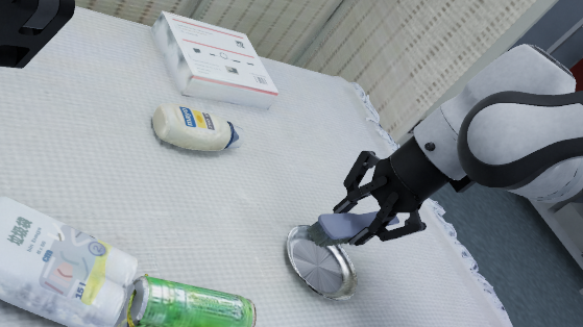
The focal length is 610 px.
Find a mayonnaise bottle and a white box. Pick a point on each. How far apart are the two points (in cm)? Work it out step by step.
Mayonnaise bottle: pixel (189, 132), depth ≈ 91.0 cm
White box: pixel (217, 50), depth ≈ 110.8 cm
Difference in the image plane ≈ 16.4 cm
Depth difference = 110.8 - 91.0 = 19.8 cm
Straight-line distance = √(difference in the image plane² + depth difference²) = √(16.4² + 19.8²) = 25.7 cm
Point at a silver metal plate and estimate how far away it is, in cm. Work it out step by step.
Position in the image: (332, 284)
Edges: (290, 231), (353, 294)
Span in the image = √((353 - 290)² + (294 - 231)²) = 89 px
Real span ≈ 13.5 cm
Distance = focal length × real span / span in the image = 610 × 13.5 / 89 = 92.5 cm
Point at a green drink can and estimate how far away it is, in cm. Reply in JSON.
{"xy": [195, 313], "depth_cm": 67.6}
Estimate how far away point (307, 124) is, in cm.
122.5
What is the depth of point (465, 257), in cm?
125.1
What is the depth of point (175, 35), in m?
1.055
